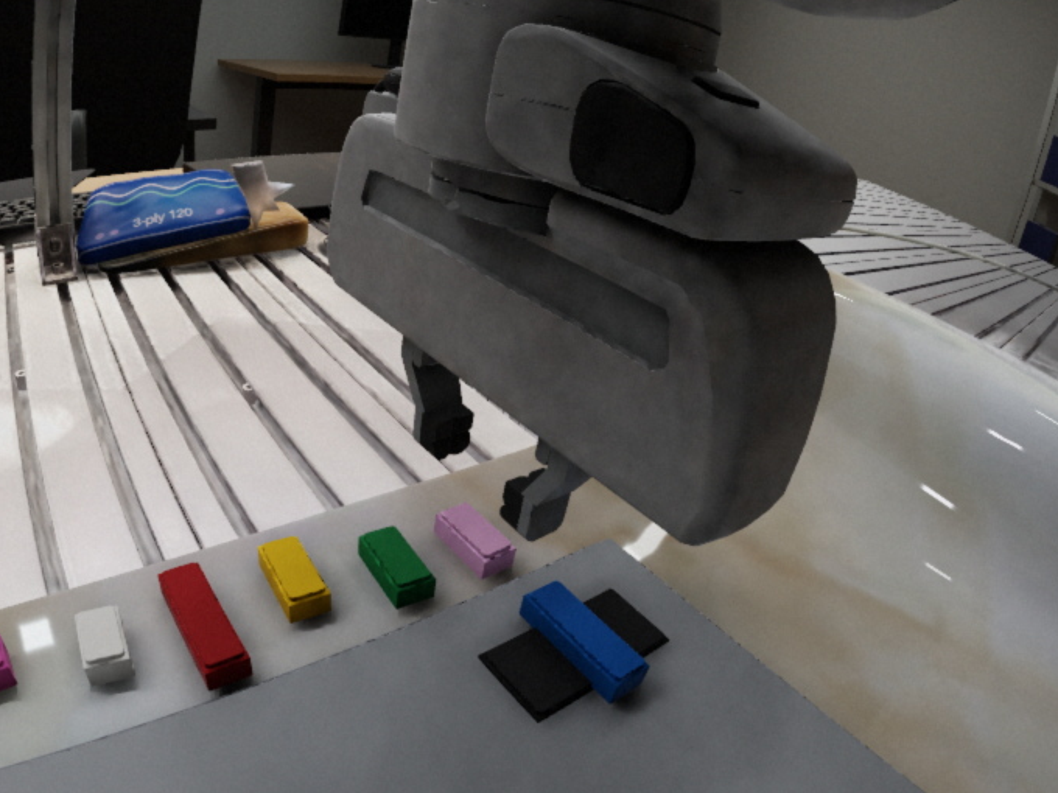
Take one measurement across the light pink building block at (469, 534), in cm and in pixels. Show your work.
True size ≈ 3.3 cm
Edges: (445, 510), (503, 568)
Apparent size = √((503 - 445)² + (568 - 510)²) = 82 px
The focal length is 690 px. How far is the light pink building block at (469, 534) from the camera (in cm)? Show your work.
Depth = focal length × true size / apparent size = 690 × 3.3 / 82 = 27.8 cm
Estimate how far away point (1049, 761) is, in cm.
20.0
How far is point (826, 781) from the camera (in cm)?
19.1
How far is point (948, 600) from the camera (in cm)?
28.5
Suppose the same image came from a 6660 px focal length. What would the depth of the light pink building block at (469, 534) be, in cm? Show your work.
Depth = focal length × true size / apparent size = 6660 × 3.3 / 82 = 268.0 cm
